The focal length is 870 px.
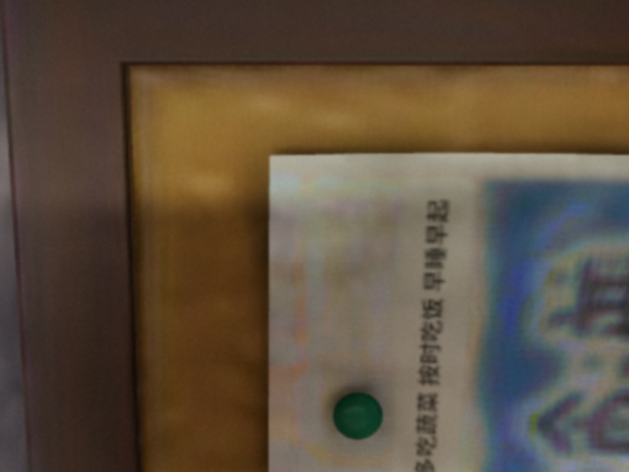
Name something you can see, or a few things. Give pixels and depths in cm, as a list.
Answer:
- green push pin [362, 414]: 19.1 cm

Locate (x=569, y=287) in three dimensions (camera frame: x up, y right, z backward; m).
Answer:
(-0.011, 0.056, -0.189)

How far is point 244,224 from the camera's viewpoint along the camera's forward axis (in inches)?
7.45

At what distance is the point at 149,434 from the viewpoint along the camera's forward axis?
0.649 ft

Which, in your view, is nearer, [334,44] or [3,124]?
[334,44]

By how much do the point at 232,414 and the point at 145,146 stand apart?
0.06 meters

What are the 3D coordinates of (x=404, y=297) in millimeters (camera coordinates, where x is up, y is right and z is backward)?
(-13, 20, -189)

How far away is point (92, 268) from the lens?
18.5cm

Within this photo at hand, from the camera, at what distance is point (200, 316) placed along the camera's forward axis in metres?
0.19

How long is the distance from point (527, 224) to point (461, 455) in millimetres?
55

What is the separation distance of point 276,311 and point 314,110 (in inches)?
1.75

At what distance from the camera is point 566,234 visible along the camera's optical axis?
0.19 metres

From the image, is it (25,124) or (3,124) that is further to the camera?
(3,124)

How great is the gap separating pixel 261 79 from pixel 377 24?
0.088 ft

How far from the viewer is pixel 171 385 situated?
0.20m

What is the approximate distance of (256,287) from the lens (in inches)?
7.55

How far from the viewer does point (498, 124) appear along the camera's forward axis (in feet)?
0.61

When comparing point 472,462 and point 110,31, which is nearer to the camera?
point 110,31
